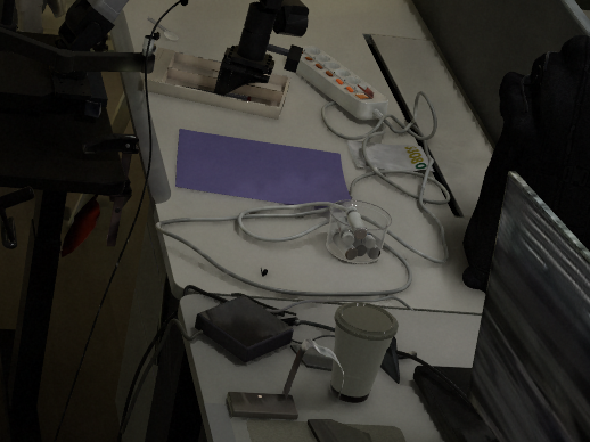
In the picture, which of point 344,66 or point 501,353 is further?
point 344,66

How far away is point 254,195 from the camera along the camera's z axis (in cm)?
387.0

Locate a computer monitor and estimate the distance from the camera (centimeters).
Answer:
[548,311], 293.6 centimeters

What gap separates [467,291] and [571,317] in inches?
32.29

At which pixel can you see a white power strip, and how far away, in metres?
(321,76), 4.353 metres

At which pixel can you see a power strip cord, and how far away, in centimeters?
[373,173], 404.1 centimeters

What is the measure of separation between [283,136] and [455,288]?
24.28 inches

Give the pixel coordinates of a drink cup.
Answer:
(357, 358)

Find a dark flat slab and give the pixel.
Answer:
[335, 435]

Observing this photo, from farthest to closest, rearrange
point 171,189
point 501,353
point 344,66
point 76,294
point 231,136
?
point 76,294 → point 344,66 → point 231,136 → point 171,189 → point 501,353

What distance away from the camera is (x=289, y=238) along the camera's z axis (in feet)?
12.135

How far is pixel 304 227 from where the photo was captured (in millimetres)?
3795

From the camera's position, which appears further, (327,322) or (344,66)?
(344,66)

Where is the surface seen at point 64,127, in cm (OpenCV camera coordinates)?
(-43.4, -17.7, 393.5)

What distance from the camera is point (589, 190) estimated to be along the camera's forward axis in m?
3.579

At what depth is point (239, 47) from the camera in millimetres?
4169

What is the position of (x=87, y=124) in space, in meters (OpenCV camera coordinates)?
(-0.395, -0.183, 3.964)

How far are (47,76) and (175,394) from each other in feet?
2.460

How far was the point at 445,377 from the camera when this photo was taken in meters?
3.303

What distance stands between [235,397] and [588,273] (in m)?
0.650

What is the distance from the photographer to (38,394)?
14.065ft

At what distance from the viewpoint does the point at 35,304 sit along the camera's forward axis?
4185mm
